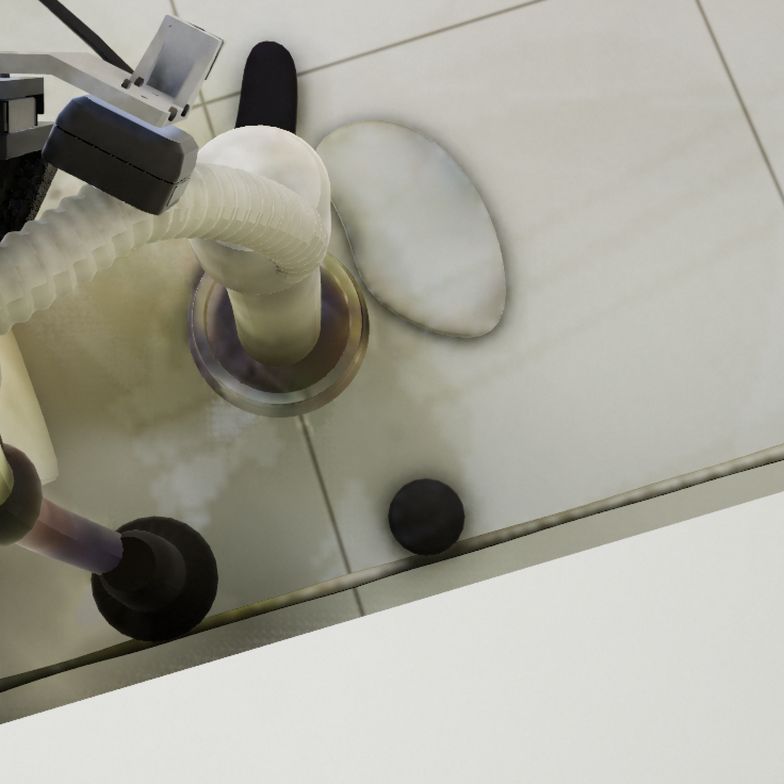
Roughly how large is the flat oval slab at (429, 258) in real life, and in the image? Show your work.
Physical size ≈ 13.8 cm
Endpoints: (375, 120), (460, 336)
Size in the image = √((460 − 375)² + (336 − 120)²) = 232 px
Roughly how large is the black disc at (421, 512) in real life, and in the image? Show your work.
Physical size ≈ 4.0 cm
Endpoints: (399, 490), (453, 544)
Size in the image = √((453 − 399)² + (544 − 490)²) = 76 px
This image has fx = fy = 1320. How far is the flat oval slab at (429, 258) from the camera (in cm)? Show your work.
Depth = focal length × physical size / size in the image = 1320 × 13.8 / 232 = 78.5 cm
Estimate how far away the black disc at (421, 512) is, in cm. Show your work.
Depth = focal length × physical size / size in the image = 1320 × 4.0 / 76 = 69.5 cm
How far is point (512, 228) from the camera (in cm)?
76.9
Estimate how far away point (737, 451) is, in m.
0.726
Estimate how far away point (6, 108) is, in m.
0.433
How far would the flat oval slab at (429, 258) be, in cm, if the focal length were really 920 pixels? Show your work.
Depth = focal length × physical size / size in the image = 920 × 13.8 / 232 = 54.7 cm
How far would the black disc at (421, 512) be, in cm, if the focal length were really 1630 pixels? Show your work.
Depth = focal length × physical size / size in the image = 1630 × 4.0 / 76 = 85.8 cm
